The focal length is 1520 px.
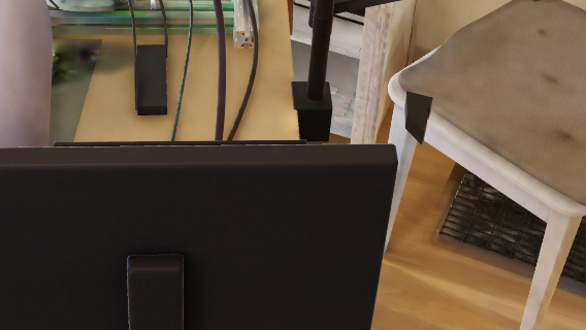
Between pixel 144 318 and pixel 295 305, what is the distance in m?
0.172

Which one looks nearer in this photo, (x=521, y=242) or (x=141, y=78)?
(x=141, y=78)

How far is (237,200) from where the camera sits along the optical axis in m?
1.589

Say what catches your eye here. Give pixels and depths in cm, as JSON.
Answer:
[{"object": "computer monitor", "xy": [279, 261], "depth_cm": 167.0}]

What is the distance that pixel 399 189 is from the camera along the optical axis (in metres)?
2.953

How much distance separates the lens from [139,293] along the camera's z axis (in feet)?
5.427

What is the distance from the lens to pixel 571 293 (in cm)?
305.2

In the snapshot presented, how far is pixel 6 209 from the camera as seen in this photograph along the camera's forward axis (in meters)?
1.574

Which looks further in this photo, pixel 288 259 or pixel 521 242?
pixel 521 242

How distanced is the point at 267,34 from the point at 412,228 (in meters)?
0.857

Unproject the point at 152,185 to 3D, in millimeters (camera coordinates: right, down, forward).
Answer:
(-143, 21, 1561)

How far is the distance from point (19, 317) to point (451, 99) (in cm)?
119.4

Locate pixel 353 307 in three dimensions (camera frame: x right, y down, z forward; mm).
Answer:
(69, 164, 1745)

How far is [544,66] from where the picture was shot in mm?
2780

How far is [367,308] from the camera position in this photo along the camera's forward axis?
1748 mm

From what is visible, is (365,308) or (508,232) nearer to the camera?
(365,308)

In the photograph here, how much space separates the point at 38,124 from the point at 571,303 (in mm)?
1369

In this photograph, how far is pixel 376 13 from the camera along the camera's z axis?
2.893 meters
